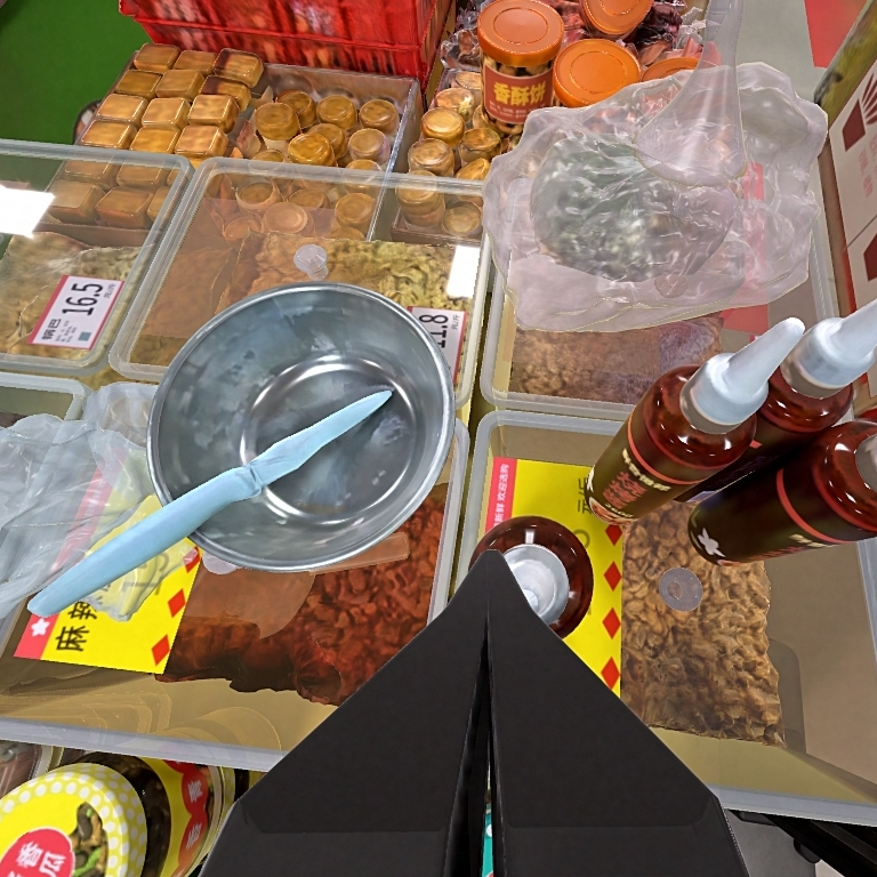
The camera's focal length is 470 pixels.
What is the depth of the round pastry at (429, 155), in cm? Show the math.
Actual size ≈ 5.6 cm
Endpoints: (408, 151), (454, 161)
Size in pixels = √((454 - 408)² + (161 - 151)²) = 47 px
Distance = focal length · actual size / size in pixels = 470 · 5.6 / 47 = 56.0 cm
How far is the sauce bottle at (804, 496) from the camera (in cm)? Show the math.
Actual size ≈ 5.0 cm
Endpoints: (789, 450), (821, 547)
Size in pixels = √((821 - 789)² + (547 - 450)²) = 102 px
Distance = focal length · actual size / size in pixels = 470 · 5.0 / 102 = 23.0 cm
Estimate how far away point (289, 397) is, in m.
0.363
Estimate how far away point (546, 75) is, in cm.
53.9
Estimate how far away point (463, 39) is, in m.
0.676
